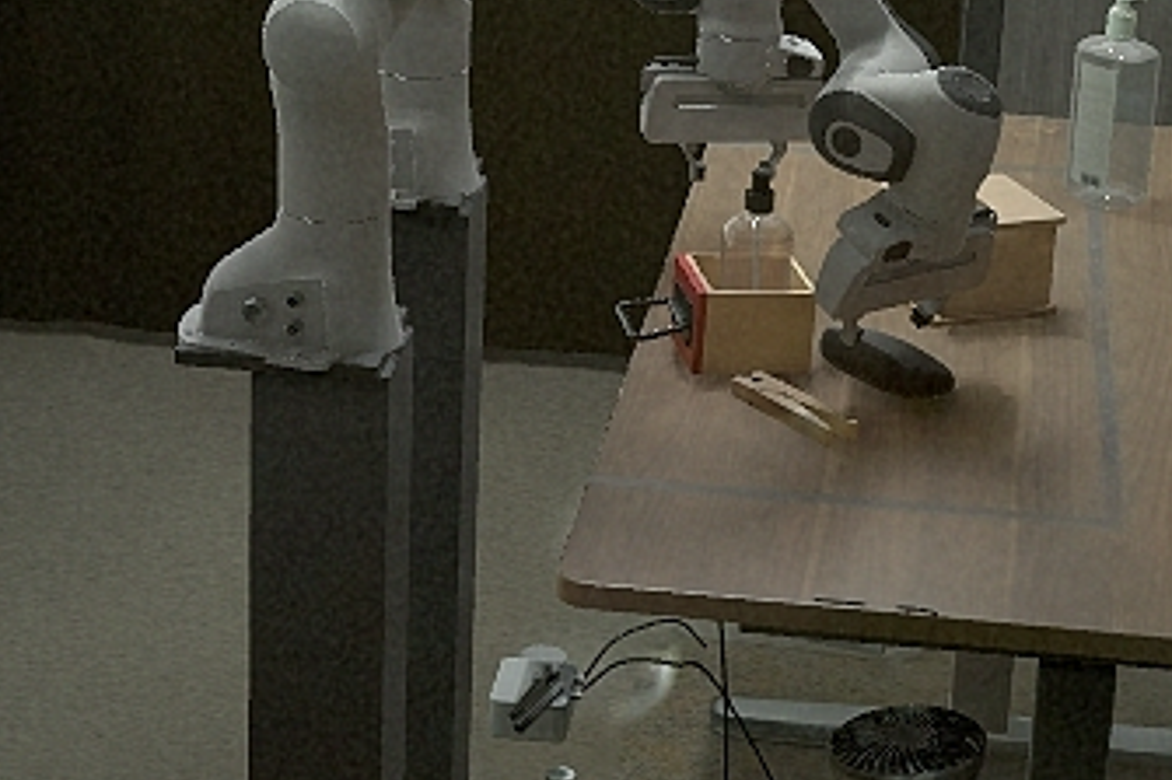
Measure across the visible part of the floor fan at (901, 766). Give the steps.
Actual size: about 19.4 cm
Edge pixels: (829, 766), (982, 766)
Apparent size = 982 - 829 = 153 px
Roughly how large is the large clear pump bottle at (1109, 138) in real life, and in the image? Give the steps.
Actual size: about 19.9 cm
Edge pixels: (1102, 209), (1119, 39)
Apparent size = sqrt((1119 - 1102)^2 + (209 - 39)^2) = 171 px
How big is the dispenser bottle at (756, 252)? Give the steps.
Actual size: about 7.6 cm
Edge pixels: (754, 289), (759, 213)
Apparent size = sqrt((759 - 754)^2 + (289 - 213)^2) = 76 px
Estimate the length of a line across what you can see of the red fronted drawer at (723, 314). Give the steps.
Actual size: about 20.2 cm
Edge pixels: (616, 314), (814, 314)
Apparent size = 814 - 616 = 198 px
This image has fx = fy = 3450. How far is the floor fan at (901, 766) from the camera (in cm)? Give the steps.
Depth = focal length * actual size / apparent size = 3450 * 19.4 / 153 = 437.5 cm
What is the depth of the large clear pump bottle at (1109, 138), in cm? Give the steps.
Depth = focal length * actual size / apparent size = 3450 * 19.9 / 171 = 401.5 cm
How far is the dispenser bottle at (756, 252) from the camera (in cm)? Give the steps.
Depth = focal length * actual size / apparent size = 3450 * 7.6 / 76 = 345.0 cm
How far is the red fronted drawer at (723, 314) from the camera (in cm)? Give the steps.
Depth = focal length * actual size / apparent size = 3450 * 20.2 / 198 = 352.0 cm
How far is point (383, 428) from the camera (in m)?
3.43
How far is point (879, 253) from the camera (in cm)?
329.9
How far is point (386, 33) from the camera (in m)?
3.33
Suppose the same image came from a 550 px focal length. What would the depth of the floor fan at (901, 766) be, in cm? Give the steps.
Depth = focal length * actual size / apparent size = 550 * 19.4 / 153 = 69.7 cm
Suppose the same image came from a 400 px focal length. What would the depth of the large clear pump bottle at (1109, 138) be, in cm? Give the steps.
Depth = focal length * actual size / apparent size = 400 * 19.9 / 171 = 46.5 cm
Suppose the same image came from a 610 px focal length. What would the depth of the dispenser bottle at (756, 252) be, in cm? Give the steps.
Depth = focal length * actual size / apparent size = 610 * 7.6 / 76 = 61.0 cm
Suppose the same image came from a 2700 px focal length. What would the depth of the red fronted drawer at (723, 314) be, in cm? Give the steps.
Depth = focal length * actual size / apparent size = 2700 * 20.2 / 198 = 275.5 cm
